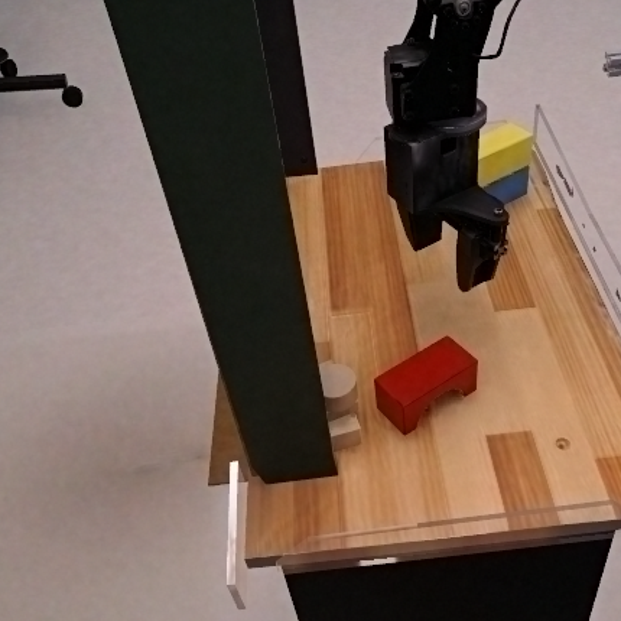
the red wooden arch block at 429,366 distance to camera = 0.436m.
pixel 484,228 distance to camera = 0.403m.
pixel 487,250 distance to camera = 0.406m.
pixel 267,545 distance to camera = 0.396m.
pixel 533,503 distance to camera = 0.391m.
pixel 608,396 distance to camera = 0.438m.
